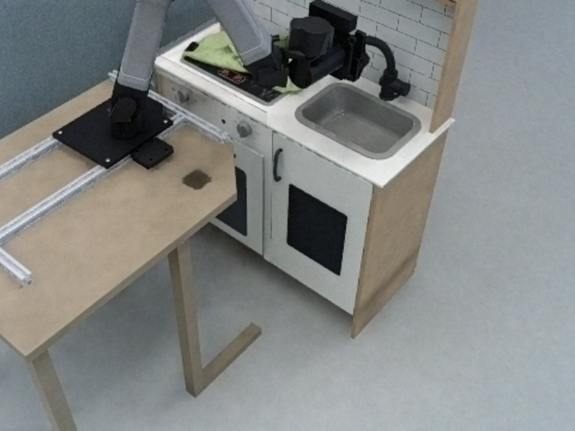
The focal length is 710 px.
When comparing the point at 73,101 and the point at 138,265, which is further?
the point at 73,101

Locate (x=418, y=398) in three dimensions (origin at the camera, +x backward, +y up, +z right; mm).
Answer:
(-1669, -426, 306)

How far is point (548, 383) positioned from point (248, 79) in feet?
3.306

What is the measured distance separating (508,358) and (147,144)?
1.016 metres

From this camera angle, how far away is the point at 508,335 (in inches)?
70.92

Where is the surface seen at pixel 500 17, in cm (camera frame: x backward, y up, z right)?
(-290.7, 80.5, 86.3)

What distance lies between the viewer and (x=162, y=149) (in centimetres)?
138.6

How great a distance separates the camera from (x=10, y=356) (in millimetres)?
1715

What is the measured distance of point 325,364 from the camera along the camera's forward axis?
1726 millimetres

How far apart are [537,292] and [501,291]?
3.75 inches

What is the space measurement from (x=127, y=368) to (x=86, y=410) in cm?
13.5

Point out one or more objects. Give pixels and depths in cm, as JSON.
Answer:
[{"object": "white door", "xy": [307, 213], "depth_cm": 160.5}]

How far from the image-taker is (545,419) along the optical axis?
64.57 inches

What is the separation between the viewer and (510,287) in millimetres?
1911

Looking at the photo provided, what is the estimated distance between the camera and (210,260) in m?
1.948

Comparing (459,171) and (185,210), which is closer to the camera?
(185,210)

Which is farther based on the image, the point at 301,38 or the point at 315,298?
the point at 315,298

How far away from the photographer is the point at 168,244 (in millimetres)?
1235
